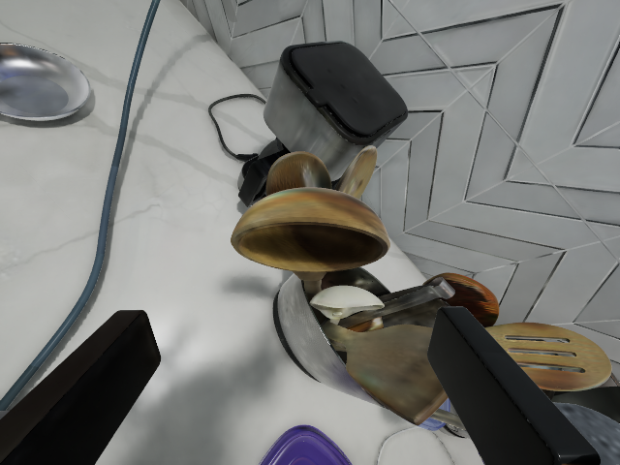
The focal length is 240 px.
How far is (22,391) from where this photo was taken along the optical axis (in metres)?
0.249

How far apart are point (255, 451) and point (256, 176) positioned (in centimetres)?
36.0

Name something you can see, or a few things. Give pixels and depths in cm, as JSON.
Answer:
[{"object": "wooden spoon", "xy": [282, 238], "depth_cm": 14.5}, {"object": "off-white utensil", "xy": [352, 301], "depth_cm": 24.6}, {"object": "metal bowl", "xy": [24, 82], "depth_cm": 36.3}]

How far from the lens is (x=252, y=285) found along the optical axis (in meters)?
0.399

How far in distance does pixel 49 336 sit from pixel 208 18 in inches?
26.95

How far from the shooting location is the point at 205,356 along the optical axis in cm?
33.2

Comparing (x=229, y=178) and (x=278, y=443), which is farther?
(x=229, y=178)

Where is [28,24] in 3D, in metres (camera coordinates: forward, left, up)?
(0.401, 0.466, 0.344)

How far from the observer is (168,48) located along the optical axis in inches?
20.28

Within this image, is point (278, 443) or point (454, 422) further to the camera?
point (278, 443)

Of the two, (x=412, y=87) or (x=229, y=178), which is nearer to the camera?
(x=412, y=87)

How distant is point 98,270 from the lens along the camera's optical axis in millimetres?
293

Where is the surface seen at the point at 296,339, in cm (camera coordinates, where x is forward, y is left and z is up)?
(31.7, 1.7, -14.0)

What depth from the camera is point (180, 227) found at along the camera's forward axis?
38.4cm

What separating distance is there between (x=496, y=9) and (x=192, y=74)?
1.747ft

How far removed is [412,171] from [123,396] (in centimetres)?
50.6

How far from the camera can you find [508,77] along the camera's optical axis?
0.324m

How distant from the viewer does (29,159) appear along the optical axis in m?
0.330
